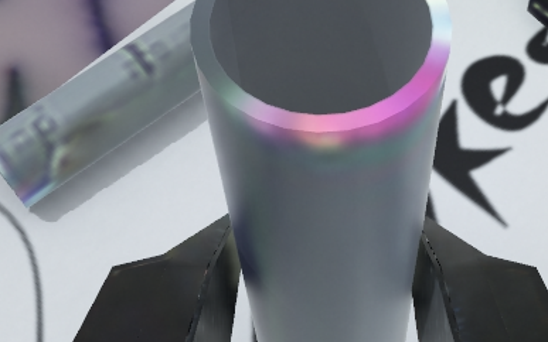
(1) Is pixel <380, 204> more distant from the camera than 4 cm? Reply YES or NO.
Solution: YES
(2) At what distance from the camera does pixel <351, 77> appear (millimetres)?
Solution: ~113 mm
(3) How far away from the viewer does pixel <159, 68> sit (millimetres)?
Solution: ~229 mm
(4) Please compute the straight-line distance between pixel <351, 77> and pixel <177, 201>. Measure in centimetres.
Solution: ~12.3 cm
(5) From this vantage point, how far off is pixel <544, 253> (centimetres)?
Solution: ~21.3 cm
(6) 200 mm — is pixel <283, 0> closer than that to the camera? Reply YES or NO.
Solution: YES
